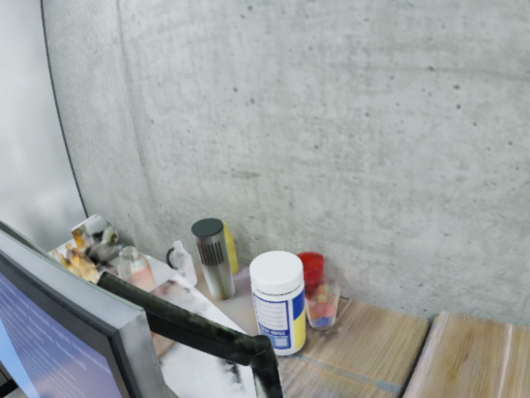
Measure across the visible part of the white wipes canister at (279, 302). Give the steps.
True span ≈ 9.9 cm
Edge pixels: (254, 305), (304, 300)
Span in pixels = √((304 − 254)² + (305 − 300)²) = 50 px
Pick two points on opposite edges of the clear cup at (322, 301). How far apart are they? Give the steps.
True span ≈ 12.6 cm
Edge pixels: (322, 276), (322, 330)
Span in pixels = 330 − 276 = 54 px
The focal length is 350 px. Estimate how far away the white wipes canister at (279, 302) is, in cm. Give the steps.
Depth = focal length × true span / span in pixels = 350 × 9.9 / 50 = 69.3 cm
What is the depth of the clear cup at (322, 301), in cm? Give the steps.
Depth = focal length × true span / span in pixels = 350 × 12.6 / 54 = 81.7 cm
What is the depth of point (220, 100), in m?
0.858
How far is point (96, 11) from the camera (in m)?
1.027
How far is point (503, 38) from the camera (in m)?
0.477
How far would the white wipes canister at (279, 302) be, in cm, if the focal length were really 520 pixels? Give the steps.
Depth = focal length × true span / span in pixels = 520 × 9.9 / 50 = 103.0 cm
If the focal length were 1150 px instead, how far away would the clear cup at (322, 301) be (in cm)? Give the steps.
Depth = focal length × true span / span in pixels = 1150 × 12.6 / 54 = 268.3 cm
